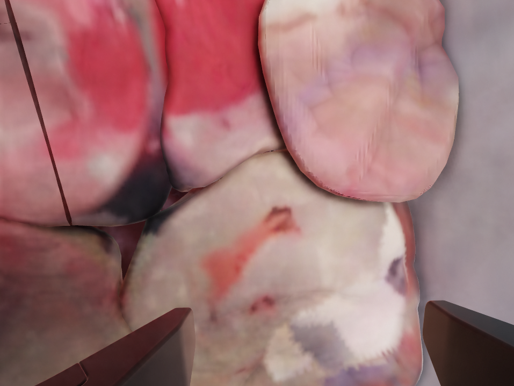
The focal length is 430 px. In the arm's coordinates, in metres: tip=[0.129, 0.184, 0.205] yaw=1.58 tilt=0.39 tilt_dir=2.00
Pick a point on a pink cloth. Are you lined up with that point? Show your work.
Pink cloth: at (379, 45)
Going straight down, the gripper lands at: (207, 253)
Offset right in the image ≈ 0.076 m
Offset up in the image ≈ 0.092 m
Image right, in the arm's axes = (cos(yaw), sin(yaw)) = (cos(1.58), sin(1.58)) = (-0.009, 1.000)
Image up, in the arm's axes = (-sin(yaw), cos(yaw)) = (-1.000, -0.009)
Move = offset right * image right + offset up * image up = 0.076 * (-0.009, 1.000) + 0.092 * (-1.000, -0.009) = (-0.093, 0.075) m
Goal = tip + move = (0.129, 0.184) + (-0.093, 0.075) = (0.036, 0.259) m
Distance to move = sqrt((-0.093)^2 + 0.075^2) = 0.119 m
Lined up (within 0.02 m)? 0.119 >= 0.02, so no
